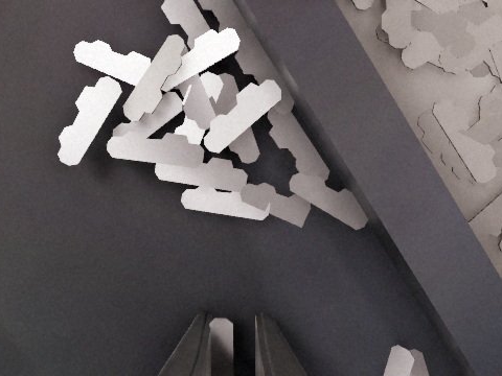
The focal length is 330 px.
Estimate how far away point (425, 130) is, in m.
0.06
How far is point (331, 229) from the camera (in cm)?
6.3
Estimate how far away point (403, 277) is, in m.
0.06
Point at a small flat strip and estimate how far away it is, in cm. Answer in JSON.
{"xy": [221, 136], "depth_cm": 5.6}
